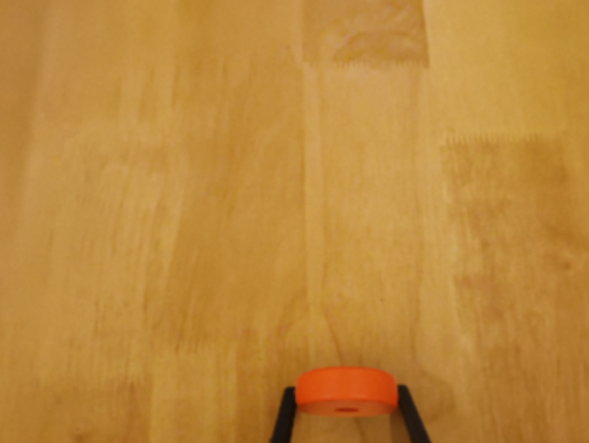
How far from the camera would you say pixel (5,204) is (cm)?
16.7 centimeters.

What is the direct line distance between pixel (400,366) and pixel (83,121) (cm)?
21.8 centimeters.

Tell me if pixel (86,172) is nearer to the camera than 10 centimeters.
No.

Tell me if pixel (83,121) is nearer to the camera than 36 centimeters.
Yes.

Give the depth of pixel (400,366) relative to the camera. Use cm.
12.6 centimeters.

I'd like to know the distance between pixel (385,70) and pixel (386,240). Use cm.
10.2 centimeters.

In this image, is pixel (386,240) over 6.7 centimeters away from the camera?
Yes.

